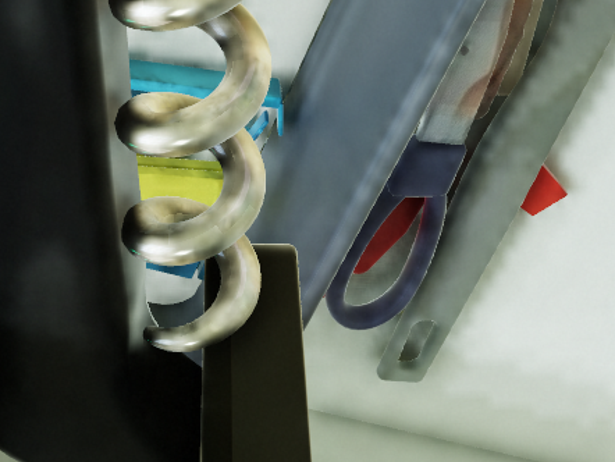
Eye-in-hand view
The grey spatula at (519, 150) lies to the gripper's right.
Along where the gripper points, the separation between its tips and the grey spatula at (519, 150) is 20.5 cm.
